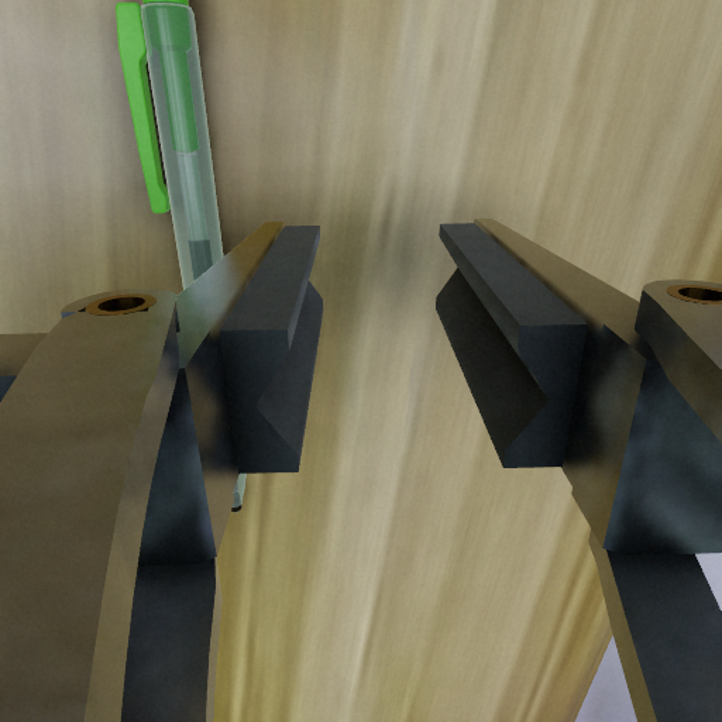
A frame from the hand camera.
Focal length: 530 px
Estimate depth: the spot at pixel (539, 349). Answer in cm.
Estimated at 6.0 cm.

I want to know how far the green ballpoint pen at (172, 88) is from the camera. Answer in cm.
The depth is 11.2 cm.

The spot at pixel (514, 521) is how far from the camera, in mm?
Approximately 212 mm.

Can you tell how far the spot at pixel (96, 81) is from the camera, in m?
About 0.117 m from the camera.

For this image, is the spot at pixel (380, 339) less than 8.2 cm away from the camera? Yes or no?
no

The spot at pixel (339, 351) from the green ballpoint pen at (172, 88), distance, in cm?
Looks like 8.0 cm.

